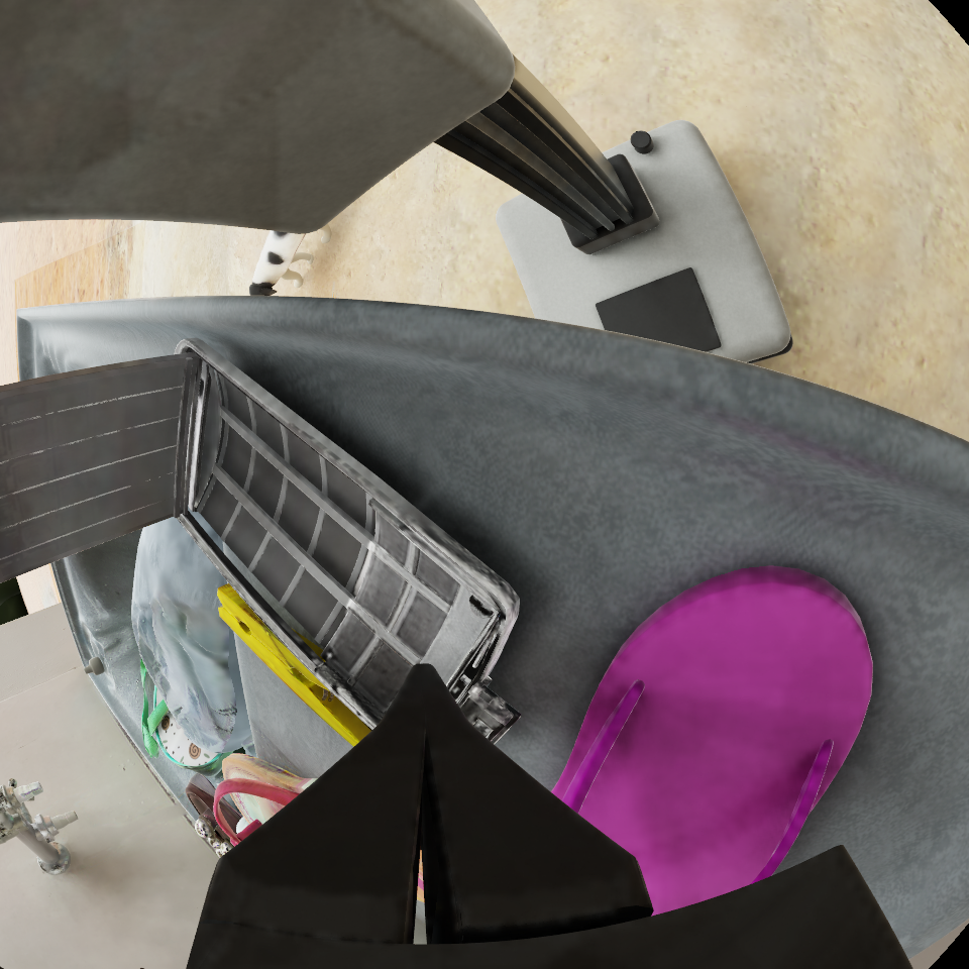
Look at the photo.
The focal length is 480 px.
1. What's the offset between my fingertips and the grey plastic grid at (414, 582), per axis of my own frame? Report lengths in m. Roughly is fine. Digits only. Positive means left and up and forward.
[0.00, 0.01, 0.03]
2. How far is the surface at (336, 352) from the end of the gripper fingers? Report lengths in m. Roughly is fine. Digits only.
0.09
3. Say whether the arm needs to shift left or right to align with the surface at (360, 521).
left
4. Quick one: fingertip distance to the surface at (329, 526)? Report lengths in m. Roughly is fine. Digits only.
0.07
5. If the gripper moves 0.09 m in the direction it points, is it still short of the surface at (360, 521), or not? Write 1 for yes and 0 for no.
0
